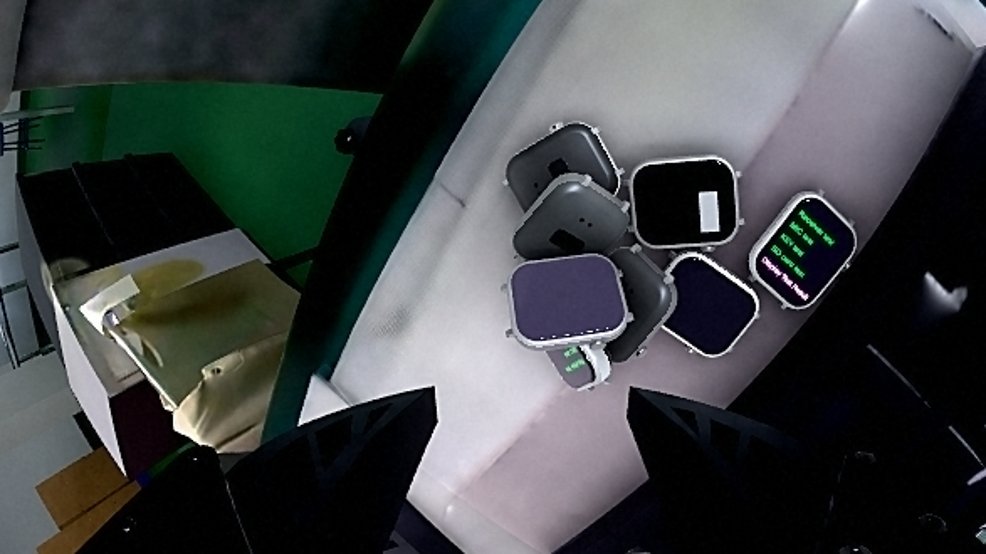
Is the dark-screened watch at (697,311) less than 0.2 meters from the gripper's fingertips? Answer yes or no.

Yes.

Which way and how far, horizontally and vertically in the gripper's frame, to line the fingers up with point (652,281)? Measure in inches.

The sideways and vertical offset from the gripper's axis to point (652,281) is 1.9 inches to the right and 1.0 inches up.

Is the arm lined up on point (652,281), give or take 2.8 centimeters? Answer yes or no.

No.

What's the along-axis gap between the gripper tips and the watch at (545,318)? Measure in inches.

2.0 inches ahead.

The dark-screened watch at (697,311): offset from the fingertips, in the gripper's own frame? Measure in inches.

Move the gripper 2.8 inches to the right, 0.5 inches up and 2.5 inches forward.

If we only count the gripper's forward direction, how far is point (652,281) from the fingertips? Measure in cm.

6.0 centimeters or so.

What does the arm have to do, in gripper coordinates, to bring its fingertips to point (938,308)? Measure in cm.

Using the gripper's own axes, the move from the fingertips to point (938,308) is 19.1 centimeters to the right, 1.8 centimeters up and 3.2 centimeters forward.

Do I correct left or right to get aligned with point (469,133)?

It's left for point (469,133).

